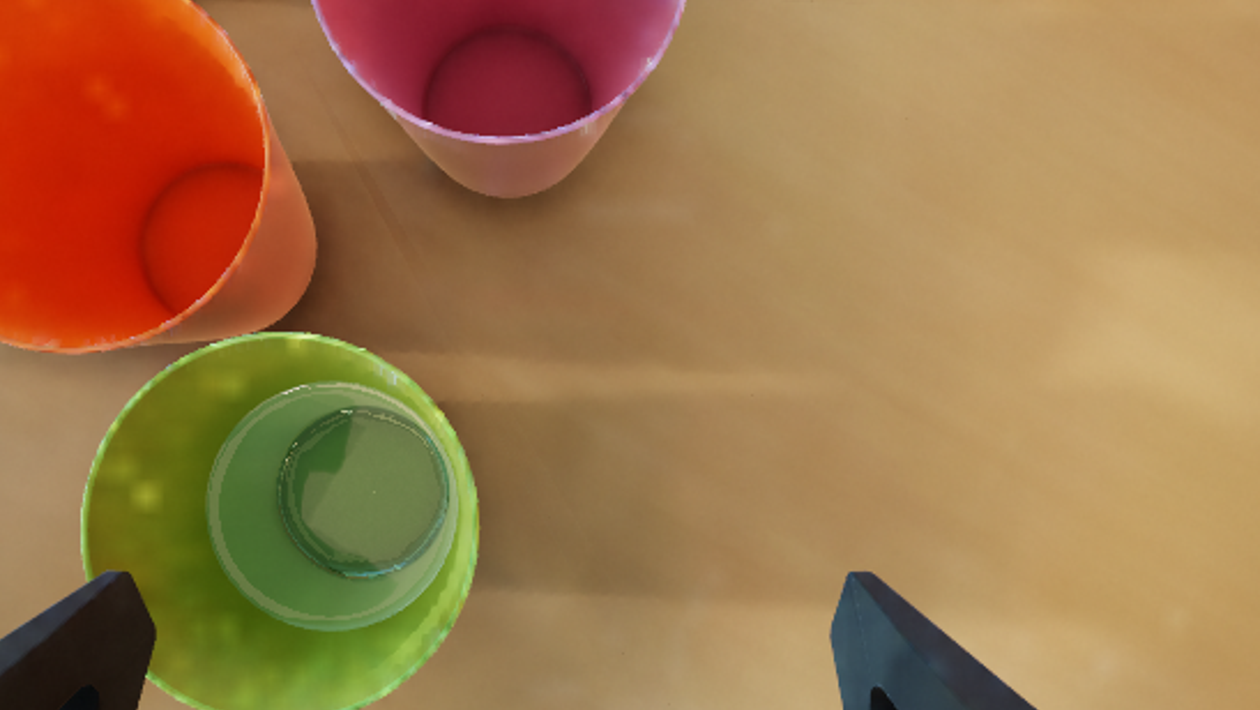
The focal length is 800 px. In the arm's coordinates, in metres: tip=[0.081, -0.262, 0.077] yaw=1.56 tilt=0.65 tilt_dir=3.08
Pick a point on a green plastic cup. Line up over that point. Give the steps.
Green plastic cup: pixel (360, 517)
Spot straight below the gripper: (508, 506)
Gap right in the image ~ -0.036 m
Gap up in the image ~ 0.002 m
Image right, in the arm's axes = (cos(yaw), sin(yaw)) = (cos(1.56), sin(1.56)) = (0.011, 1.000)
Image up, in the arm's axes = (-sin(yaw), cos(yaw)) = (-1.000, 0.011)
Move = gap right * image right + gap up * image up = -0.036 * (0.011, 1.000) + 0.002 * (-1.000, 0.011) = (-0.002, -0.036) m
New position = tip + move = (0.081, -0.262) + (-0.002, -0.036) = (0.079, -0.298) m
Distance to move = sqrt((-0.002)**2 + (-0.036)**2) = 0.036 m
Lined up to begin with (within 0.02 m)? 0.036 >= 0.02, so no
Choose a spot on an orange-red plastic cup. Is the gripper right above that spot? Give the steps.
Orange-red plastic cup: pixel (134, 213)
Spot straight below the gripper: (508, 506)
Gap right in the image ~ -0.107 m
Gap up in the image ~ 0.085 m
Image right, in the arm's axes = (cos(yaw), sin(yaw)) = (cos(1.56), sin(1.56)) = (0.011, 1.000)
Image up, in the arm's axes = (-sin(yaw), cos(yaw)) = (-1.000, 0.011)
Move = gap right * image right + gap up * image up = -0.107 * (0.011, 1.000) + 0.085 * (-1.000, 0.011) = (-0.086, -0.106) m
New position = tip + move = (0.081, -0.262) + (-0.086, -0.106) = (-0.005, -0.368) m
Distance to move = sqrt((-0.086)**2 + (-0.106)**2) = 0.136 m
Lined up (within 0.02 m)? 0.136 >= 0.02, so no
